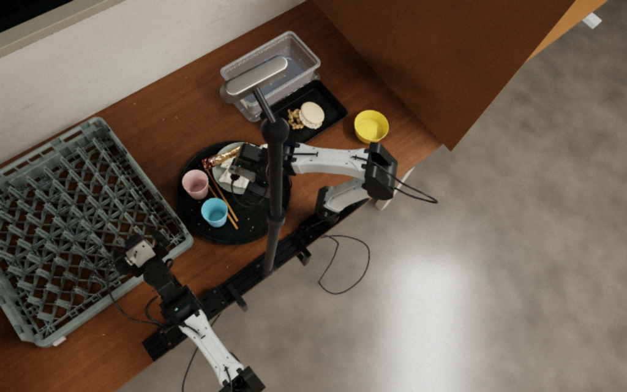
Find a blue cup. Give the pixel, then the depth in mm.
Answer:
[212, 211], 1381 mm

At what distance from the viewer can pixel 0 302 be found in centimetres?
115.1

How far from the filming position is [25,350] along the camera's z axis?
119.8cm

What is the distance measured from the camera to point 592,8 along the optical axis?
1.908 metres

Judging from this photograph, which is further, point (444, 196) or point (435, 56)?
point (444, 196)

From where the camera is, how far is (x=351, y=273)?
2117 millimetres

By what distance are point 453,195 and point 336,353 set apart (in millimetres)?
1012

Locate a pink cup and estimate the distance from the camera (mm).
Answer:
(198, 178), 1390 mm

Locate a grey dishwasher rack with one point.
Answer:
(54,157)

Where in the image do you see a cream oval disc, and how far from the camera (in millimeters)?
(308, 111), 1527 millimeters

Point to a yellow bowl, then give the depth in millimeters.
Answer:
[373, 131], 1561 millimeters

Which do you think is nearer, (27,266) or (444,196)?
(27,266)

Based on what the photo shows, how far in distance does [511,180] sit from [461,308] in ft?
2.539

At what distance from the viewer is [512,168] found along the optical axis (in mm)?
2426

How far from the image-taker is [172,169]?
143.7 centimetres

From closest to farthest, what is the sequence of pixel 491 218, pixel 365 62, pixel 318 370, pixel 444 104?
pixel 444 104
pixel 365 62
pixel 318 370
pixel 491 218

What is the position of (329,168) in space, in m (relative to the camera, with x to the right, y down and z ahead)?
(0.038, -0.065, 1.047)

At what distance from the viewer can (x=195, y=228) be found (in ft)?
4.430

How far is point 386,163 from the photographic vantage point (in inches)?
41.93

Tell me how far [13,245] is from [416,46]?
136.5cm

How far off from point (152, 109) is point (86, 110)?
20.5cm

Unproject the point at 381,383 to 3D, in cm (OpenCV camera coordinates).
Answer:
(30.1, 82.5, 194.6)
